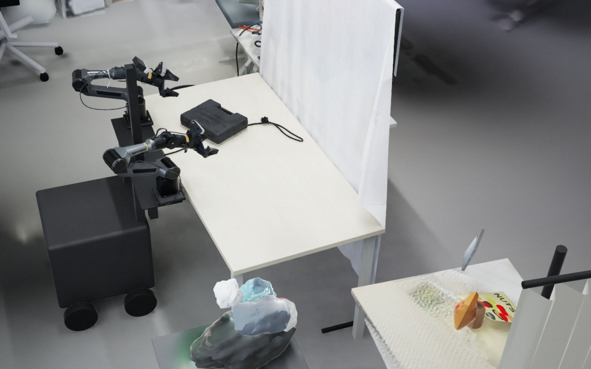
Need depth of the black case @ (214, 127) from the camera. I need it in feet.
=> 13.3
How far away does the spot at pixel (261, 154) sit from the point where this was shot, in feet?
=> 13.1
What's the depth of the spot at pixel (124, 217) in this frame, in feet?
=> 12.9
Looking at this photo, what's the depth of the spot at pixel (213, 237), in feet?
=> 11.6
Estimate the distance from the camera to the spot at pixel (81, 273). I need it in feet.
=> 12.9
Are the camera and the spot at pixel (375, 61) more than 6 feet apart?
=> Yes.
